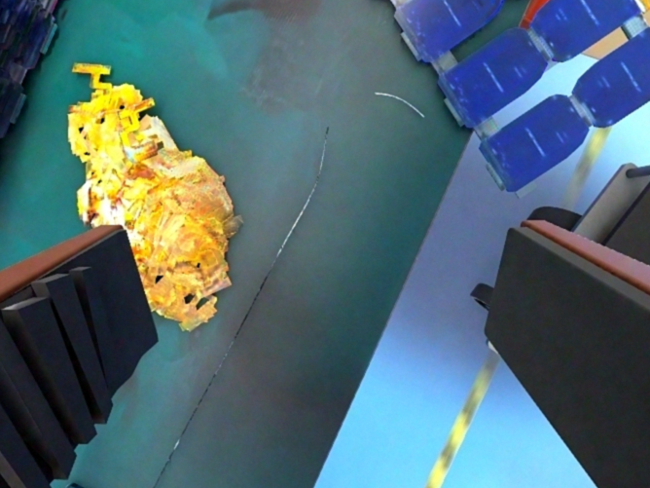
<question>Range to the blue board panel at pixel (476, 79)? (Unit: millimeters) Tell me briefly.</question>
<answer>Around 172 mm.</answer>
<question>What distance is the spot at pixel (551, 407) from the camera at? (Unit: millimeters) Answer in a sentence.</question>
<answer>The spot at pixel (551, 407) sits about 50 mm away.</answer>
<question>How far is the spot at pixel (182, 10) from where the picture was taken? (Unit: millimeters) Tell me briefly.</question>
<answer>172 mm, roughly.</answer>
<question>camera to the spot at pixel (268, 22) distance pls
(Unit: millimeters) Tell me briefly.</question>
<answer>About 173 mm from the camera.</answer>
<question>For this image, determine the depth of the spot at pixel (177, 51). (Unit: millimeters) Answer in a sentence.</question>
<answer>It's roughly 173 mm from the lens.</answer>
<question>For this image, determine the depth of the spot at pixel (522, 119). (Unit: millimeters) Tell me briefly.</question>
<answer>174 mm from the camera.</answer>
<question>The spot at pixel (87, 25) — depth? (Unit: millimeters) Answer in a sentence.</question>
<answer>That's 171 mm.</answer>
